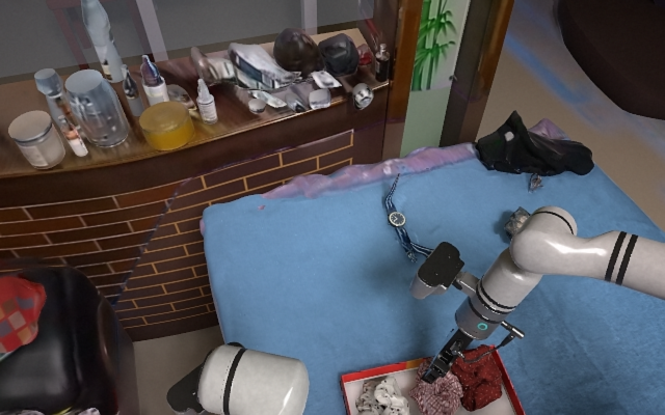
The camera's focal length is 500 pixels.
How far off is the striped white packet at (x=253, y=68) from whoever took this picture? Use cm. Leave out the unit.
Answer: 118.0
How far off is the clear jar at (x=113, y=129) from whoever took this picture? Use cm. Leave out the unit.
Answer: 106.1
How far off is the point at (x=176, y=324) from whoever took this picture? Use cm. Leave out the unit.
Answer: 166.1
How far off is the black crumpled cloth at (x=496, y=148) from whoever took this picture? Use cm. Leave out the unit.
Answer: 115.4
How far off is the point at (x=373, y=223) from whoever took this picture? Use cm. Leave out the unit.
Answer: 107.7
